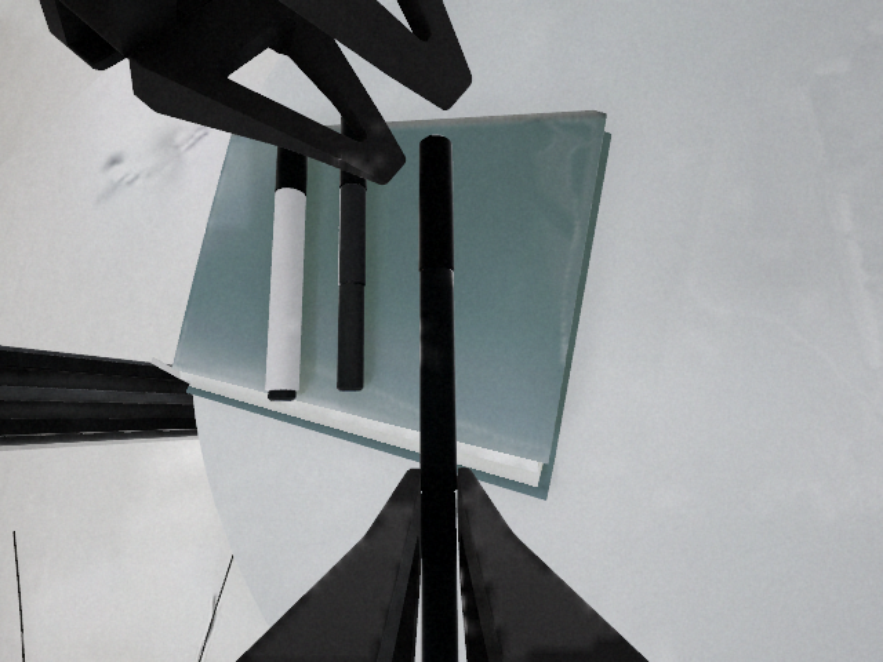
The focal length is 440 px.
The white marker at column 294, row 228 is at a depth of 216 millimeters.
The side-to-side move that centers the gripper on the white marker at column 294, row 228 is 71 millimeters left.
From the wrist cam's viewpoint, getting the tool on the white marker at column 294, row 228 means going up.
